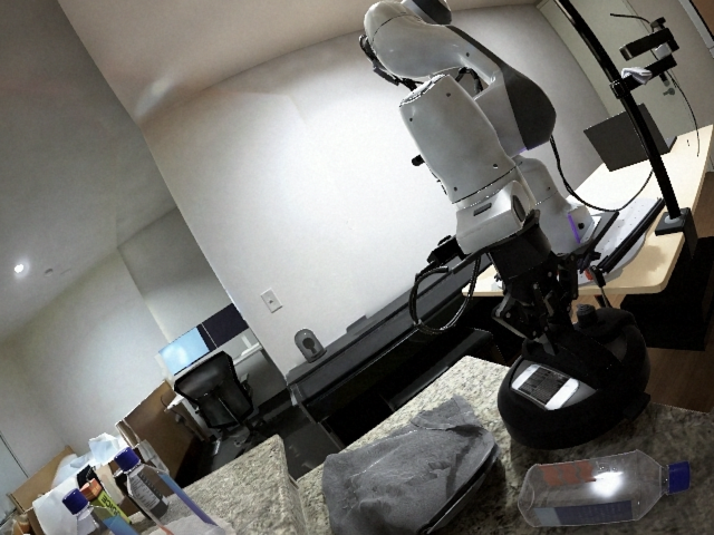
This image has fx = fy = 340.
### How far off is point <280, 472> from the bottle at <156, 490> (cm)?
I get 21.7 cm.

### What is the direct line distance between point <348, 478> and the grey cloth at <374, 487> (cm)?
Around 12.4 cm, point to point.

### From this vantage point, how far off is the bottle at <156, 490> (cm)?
30.6 cm.

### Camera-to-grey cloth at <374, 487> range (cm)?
I'd say 41.7 cm.

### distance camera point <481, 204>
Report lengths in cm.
Roughly 31.6 cm from the viewpoint.

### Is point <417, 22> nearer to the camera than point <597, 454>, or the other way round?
Point <597, 454> is nearer the lens.

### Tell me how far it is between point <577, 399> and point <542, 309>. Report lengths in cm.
It's about 11.6 cm.

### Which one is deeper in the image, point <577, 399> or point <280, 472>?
Probably point <280, 472>.

